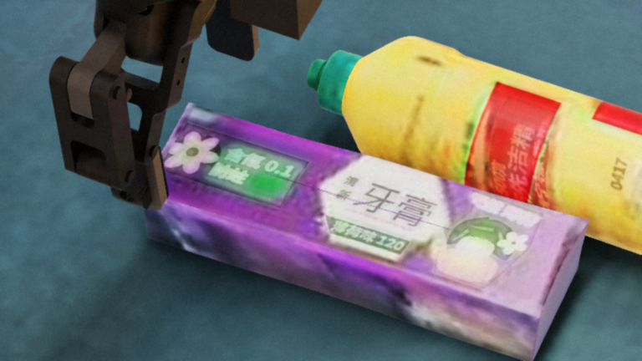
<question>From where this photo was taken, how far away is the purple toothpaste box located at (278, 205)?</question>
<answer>around 716 millimetres</answer>
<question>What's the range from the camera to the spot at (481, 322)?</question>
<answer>around 700 millimetres</answer>
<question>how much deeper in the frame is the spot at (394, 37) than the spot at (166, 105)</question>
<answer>around 189 millimetres</answer>
